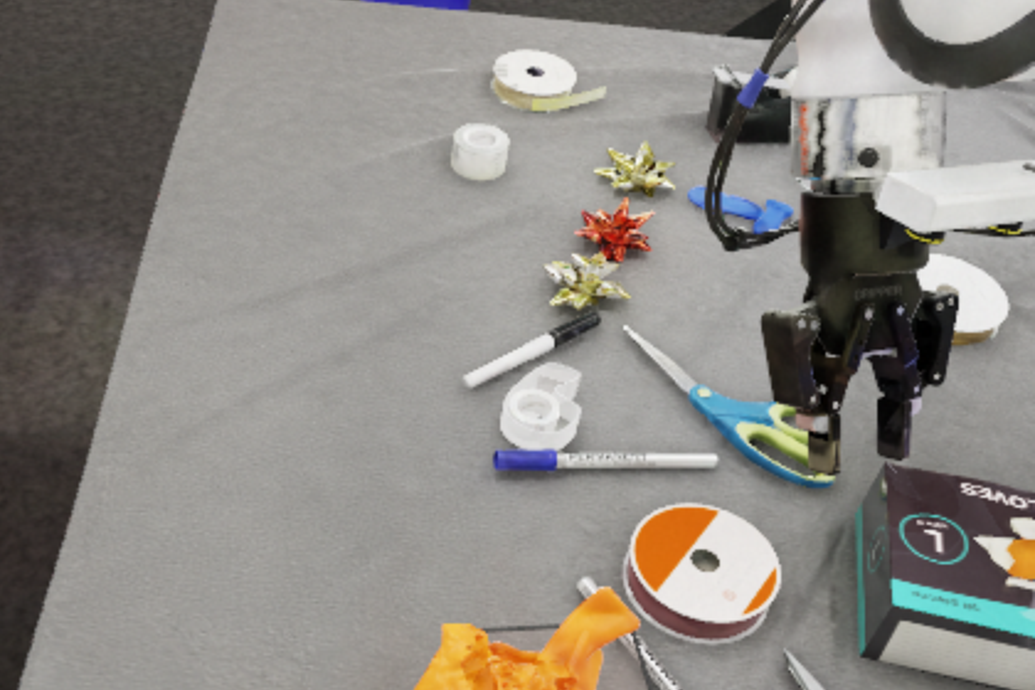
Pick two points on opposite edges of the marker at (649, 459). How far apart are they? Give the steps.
Physical span ≈ 11.9 cm
Opposite edges: (556, 459), (717, 459)
Apparent span = 717 - 556 = 161 px
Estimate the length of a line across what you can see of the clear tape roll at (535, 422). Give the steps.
Physical span ≈ 5.6 cm
Opposite edges: (503, 402), (578, 408)
Apparent span = sqrt((578 - 503)^2 + (408 - 402)^2) = 75 px
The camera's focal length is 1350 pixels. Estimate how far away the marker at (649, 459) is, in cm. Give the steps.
Distance = focal length * physical span / apparent span = 1350 * 11.9 / 161 = 99.8 cm
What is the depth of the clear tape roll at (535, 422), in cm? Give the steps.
Distance = focal length * physical span / apparent span = 1350 * 5.6 / 75 = 100.8 cm
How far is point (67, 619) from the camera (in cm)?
84.6
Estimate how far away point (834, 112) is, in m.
0.77
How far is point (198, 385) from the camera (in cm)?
100.6
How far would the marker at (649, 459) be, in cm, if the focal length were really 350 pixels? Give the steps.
Distance = focal length * physical span / apparent span = 350 * 11.9 / 161 = 25.9 cm
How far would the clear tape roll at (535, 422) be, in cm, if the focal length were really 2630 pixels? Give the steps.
Distance = focal length * physical span / apparent span = 2630 * 5.6 / 75 = 196.4 cm
